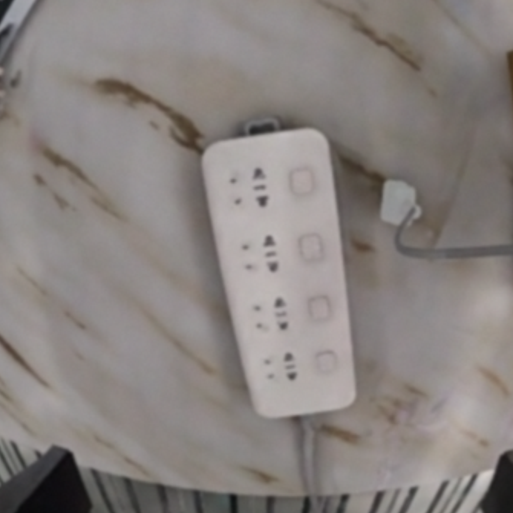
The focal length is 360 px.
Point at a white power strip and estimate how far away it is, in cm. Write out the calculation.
Location: (271, 170)
Edges: (223, 283), (343, 266)
Apparent span = sqrt((343 - 223)^2 + (283 - 266)^2) = 121 px
True span: about 7.6 cm
Depth = focal length * true span / apparent span = 360 * 7.6 / 121 = 22.6 cm
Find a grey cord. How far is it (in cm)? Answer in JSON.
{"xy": [420, 251], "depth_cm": 14.8}
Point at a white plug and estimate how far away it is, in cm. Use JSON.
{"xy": [392, 213], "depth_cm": 21.0}
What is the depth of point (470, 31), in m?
0.229
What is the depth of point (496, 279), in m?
0.262
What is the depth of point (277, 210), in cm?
21.7
